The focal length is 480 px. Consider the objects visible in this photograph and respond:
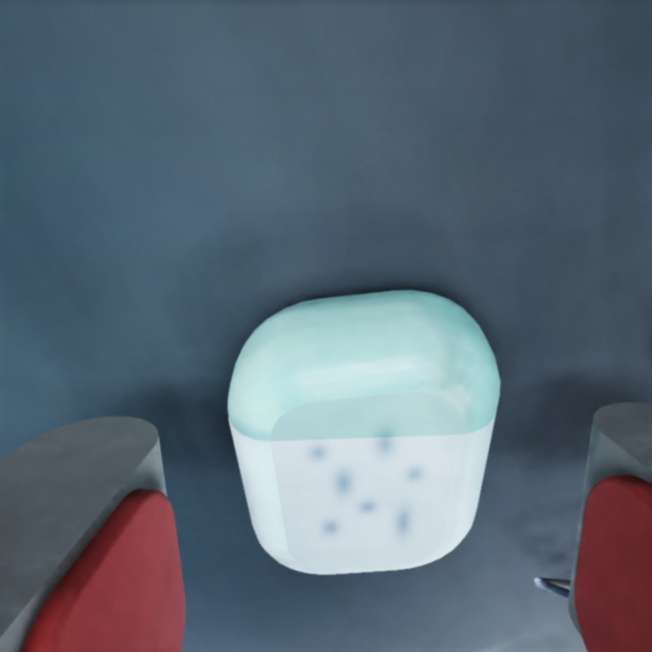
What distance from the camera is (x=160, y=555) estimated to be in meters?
0.063

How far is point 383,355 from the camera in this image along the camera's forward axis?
6.8cm

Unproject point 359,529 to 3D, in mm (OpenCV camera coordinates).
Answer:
(6, 37, 87)

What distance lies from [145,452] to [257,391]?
1.7 cm

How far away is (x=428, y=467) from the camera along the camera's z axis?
78 mm

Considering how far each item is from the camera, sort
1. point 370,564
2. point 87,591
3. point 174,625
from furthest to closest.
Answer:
1. point 370,564
2. point 174,625
3. point 87,591

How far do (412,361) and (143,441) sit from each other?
0.131 feet

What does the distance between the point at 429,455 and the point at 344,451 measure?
0.045ft

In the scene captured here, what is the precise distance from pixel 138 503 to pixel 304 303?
38 mm

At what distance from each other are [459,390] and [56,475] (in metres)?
0.055

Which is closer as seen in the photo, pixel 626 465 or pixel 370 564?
pixel 626 465

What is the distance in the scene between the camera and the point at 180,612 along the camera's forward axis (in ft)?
0.228

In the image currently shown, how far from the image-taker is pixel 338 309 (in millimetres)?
75

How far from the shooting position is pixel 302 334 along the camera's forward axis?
0.234 ft

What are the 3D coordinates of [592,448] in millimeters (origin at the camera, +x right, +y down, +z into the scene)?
(39, 18, 70)

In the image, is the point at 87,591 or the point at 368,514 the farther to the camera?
the point at 368,514

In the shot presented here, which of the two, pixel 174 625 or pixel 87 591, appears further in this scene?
pixel 174 625

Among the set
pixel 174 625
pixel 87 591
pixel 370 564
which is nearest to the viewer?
pixel 87 591

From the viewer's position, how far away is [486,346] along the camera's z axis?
73mm

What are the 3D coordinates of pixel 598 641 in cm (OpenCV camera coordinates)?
(3.7, 4.3, 6.6)

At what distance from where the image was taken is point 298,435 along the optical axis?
7.4cm

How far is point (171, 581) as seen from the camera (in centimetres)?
6.6
